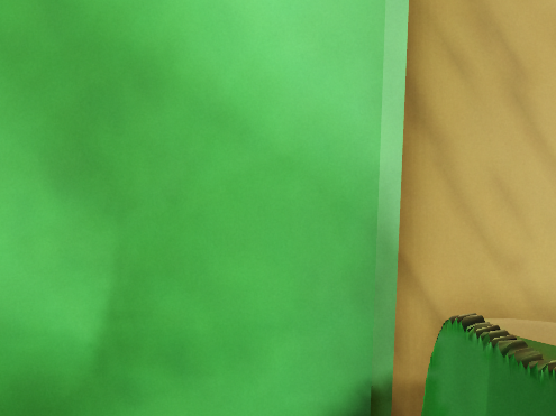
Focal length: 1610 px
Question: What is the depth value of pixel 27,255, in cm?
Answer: Around 7.6 cm.

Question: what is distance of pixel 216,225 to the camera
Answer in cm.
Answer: About 7.5 cm from the camera.

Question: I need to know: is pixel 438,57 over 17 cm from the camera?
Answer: no

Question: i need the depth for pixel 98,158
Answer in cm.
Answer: The depth is 7.4 cm.

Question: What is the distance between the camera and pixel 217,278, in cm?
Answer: Approximately 7.6 cm.

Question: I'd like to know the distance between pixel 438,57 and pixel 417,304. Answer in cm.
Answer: Straight line: 1.3 cm.

